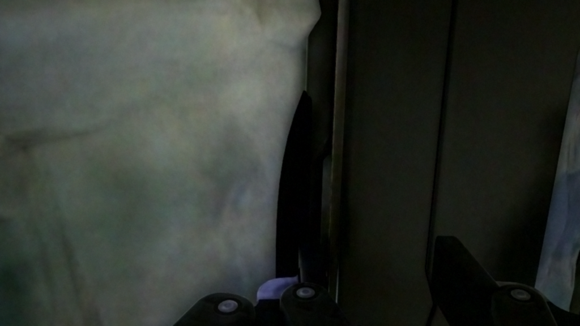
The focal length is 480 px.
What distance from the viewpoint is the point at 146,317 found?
0.412 feet

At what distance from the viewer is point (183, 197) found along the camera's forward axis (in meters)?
0.126

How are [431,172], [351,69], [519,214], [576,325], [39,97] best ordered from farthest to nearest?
[519,214] → [431,172] → [351,69] → [576,325] → [39,97]

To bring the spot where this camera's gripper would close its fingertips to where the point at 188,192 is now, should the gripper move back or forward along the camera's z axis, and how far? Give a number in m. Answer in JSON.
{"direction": "back", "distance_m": 0.035}

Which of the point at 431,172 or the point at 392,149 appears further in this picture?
the point at 431,172

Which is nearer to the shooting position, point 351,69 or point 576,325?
point 576,325

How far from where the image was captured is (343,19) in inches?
5.22

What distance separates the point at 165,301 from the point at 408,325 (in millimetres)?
113

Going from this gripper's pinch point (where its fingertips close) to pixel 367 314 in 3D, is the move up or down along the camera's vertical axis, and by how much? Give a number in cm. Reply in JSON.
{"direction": "down", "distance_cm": 2.1}

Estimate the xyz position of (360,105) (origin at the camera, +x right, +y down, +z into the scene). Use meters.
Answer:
(0.021, -0.017, 0.144)

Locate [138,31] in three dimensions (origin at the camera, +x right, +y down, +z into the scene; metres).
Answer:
(-0.030, -0.026, 0.097)

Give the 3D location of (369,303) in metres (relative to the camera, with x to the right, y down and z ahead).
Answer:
(0.028, 0.050, 0.173)

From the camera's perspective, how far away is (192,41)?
0.365 ft

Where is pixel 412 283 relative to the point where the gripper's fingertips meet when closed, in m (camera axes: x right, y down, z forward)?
(0.021, 0.015, 0.033)

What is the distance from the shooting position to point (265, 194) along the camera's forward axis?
14.8 cm

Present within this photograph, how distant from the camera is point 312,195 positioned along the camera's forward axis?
0.514 ft

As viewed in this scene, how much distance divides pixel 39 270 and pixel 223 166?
0.053 m

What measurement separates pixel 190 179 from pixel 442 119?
104 millimetres

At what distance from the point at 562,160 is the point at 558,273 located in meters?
0.099

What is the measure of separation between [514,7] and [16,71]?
198 millimetres

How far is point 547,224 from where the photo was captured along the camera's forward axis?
0.336 meters

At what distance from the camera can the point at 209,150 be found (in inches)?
5.11

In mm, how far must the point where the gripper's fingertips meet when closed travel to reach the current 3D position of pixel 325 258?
17

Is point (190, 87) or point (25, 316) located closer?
point (25, 316)

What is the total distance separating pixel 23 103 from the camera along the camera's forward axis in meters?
0.088

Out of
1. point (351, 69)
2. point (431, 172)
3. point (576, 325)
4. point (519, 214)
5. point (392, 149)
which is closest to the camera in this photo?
point (576, 325)

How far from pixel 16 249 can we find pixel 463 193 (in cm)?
17.4
